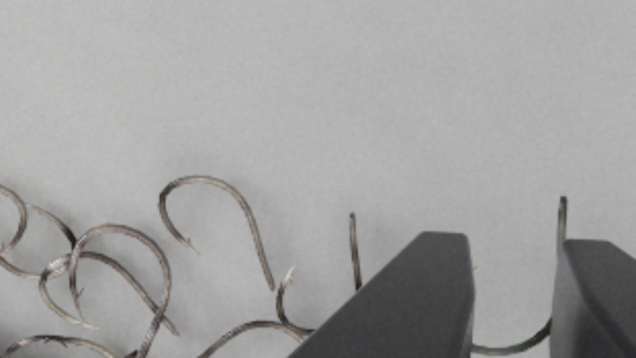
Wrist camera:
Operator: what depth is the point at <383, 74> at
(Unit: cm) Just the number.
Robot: 13.1
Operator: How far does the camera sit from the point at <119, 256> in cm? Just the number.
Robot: 14.4
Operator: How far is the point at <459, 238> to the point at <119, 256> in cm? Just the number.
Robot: 5.5
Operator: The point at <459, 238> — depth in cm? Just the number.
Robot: 10.0
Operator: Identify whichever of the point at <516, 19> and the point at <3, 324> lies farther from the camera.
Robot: point at <3, 324>
